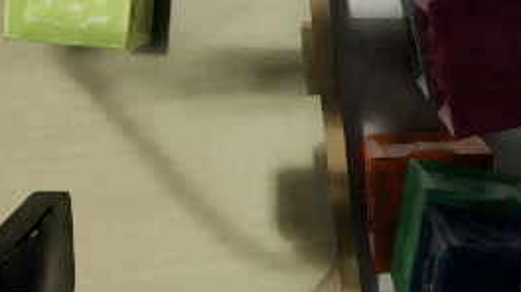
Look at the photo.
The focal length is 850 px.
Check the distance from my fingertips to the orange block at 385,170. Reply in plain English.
Close to 20.7 cm.
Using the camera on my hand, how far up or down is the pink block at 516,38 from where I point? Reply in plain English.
1.2 cm up relative to the gripper axis.
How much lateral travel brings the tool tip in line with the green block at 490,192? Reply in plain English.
Maybe 7.6 cm to the right.
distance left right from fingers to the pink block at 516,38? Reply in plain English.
7.8 cm to the right, roughly.
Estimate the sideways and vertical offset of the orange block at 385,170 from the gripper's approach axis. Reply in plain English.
The gripper should go 3.5 cm to the right and 5.5 cm down.
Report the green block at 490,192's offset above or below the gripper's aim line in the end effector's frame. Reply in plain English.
The up/down offset of the green block at 490,192 from the tool axis, in the gripper frame, is 5.5 cm down.
